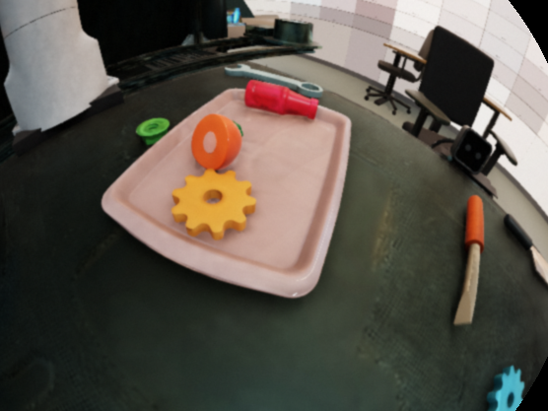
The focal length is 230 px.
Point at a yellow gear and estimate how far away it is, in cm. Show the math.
Pixel: (231, 188)
Endpoints: (173, 217), (251, 191)
Apparent span = sqrt((251 - 173)^2 + (217 - 191)^2) = 82 px
Physical span ≈ 5.3 cm
Distance = focal length * physical span / apparent span = 230 * 5.3 / 82 = 14.9 cm
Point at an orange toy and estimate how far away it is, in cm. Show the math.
Pixel: (216, 145)
Endpoints: (204, 167), (228, 118)
Apparent span = sqrt((228 - 204)^2 + (167 - 118)^2) = 55 px
Physical span ≈ 4.0 cm
Distance = focal length * physical span / apparent span = 230 * 4.0 / 55 = 16.7 cm
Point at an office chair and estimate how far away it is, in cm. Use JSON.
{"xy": [456, 71], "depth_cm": 64.5}
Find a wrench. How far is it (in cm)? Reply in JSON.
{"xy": [291, 82], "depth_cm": 29.3}
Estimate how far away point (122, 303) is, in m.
0.110
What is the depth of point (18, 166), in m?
0.191
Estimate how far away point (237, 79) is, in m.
0.319
